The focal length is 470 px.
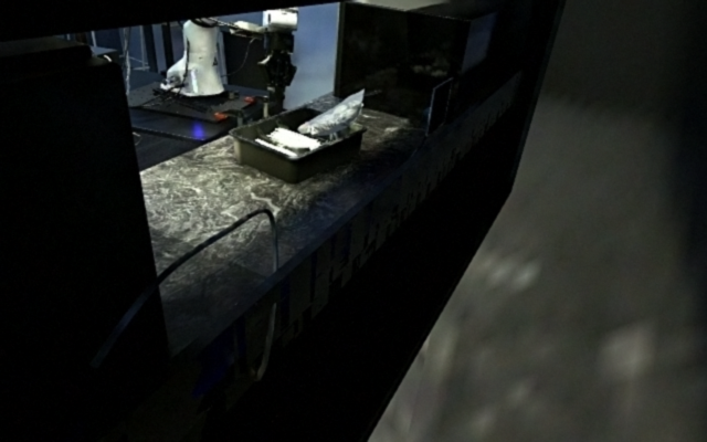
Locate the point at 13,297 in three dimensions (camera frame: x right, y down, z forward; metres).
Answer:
(-0.325, 0.074, 0.454)

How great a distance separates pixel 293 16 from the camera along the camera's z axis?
1149 mm

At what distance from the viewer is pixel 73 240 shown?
492 mm

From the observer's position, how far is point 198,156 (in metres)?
1.248

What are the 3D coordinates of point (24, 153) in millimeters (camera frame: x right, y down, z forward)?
(-292, -60, 421)

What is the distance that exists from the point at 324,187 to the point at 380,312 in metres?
0.348

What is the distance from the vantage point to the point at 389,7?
1.507m

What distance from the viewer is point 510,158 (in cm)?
281.8

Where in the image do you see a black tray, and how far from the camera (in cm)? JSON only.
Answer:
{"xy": [351, 143], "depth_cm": 128.2}

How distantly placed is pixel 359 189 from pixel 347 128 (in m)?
0.262

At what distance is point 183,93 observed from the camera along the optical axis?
1677 mm

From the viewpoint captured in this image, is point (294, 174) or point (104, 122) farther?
point (294, 174)

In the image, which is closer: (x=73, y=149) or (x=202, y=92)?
(x=73, y=149)

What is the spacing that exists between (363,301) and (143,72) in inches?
65.95

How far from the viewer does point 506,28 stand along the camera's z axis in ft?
6.124

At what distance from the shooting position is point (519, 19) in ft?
6.332

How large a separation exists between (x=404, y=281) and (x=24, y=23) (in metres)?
1.142

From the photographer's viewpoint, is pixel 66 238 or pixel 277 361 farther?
pixel 277 361
